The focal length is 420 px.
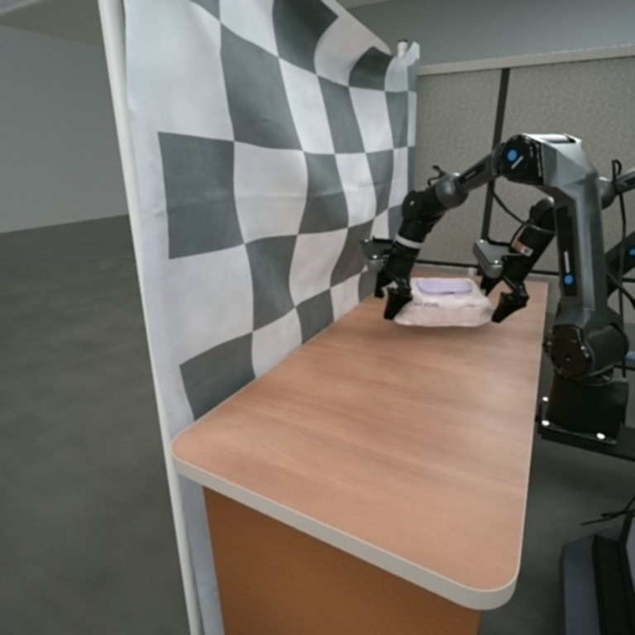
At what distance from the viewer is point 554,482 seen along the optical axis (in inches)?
59.30

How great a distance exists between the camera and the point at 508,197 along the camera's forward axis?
1.268m

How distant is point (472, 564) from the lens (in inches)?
16.41

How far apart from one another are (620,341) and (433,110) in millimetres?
964

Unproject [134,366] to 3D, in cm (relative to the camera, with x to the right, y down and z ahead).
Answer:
(-105.3, 28.3, 241.0)

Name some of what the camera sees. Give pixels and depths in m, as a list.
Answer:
- white wet wipes pack (458, 303): 0.871 m

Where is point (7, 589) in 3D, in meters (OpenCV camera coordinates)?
(-0.871, 0.762, 1.176)

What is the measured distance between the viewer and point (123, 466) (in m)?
1.633

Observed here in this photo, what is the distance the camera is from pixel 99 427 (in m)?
1.876

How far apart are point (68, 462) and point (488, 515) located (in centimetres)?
171.1

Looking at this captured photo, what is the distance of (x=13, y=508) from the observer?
4.753 ft

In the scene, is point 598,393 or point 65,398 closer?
point 598,393

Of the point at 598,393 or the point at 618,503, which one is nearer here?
the point at 598,393

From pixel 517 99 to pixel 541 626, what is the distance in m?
1.398

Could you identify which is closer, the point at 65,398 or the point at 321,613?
the point at 321,613

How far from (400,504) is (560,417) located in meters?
0.299

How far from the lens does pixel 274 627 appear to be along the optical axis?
2.093 ft

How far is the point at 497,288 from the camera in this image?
4.104 ft
